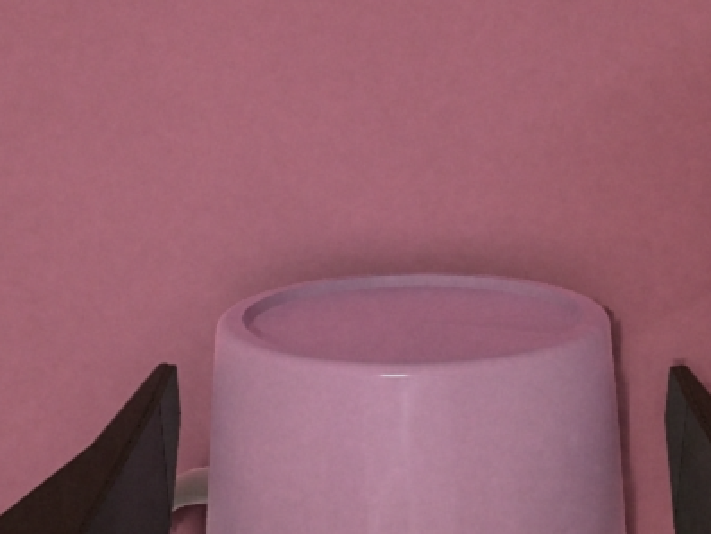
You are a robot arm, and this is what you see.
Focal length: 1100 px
Q1. Work out whether pixel 67,531 or pixel 493,260 is the more distant one.
A1. Pixel 493,260

Q2. If I'm looking through this camera, how far away is pixel 692,185 in mm?
A2. 215mm

Q3. Compare the depth of pixel 357,362 and pixel 466,189. Which is farther?
A3. Pixel 466,189

Q4. Length of the straight line joining pixel 493,260 and pixel 357,362 in mm?
A4. 70mm

